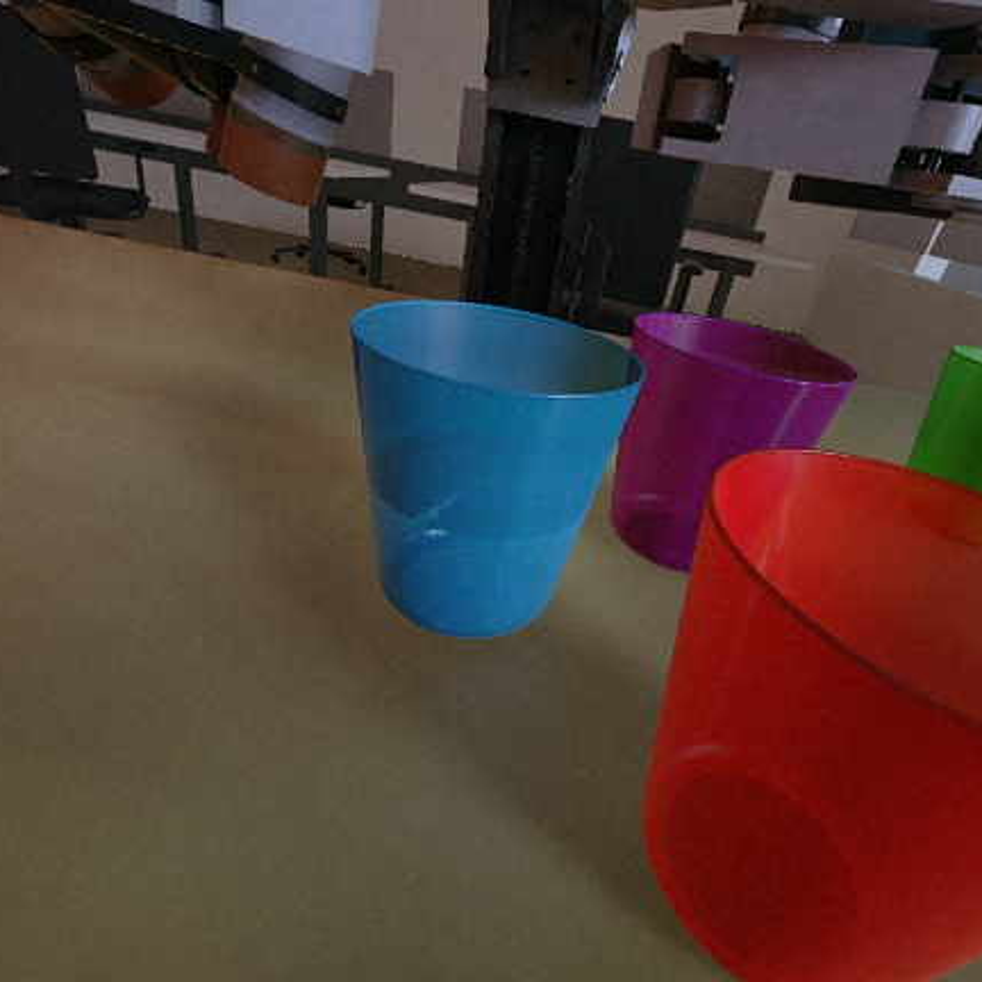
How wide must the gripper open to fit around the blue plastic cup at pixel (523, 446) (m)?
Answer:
0.062 metres
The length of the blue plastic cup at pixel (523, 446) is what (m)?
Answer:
0.104 metres
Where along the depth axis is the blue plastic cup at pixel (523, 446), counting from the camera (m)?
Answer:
0.128 metres
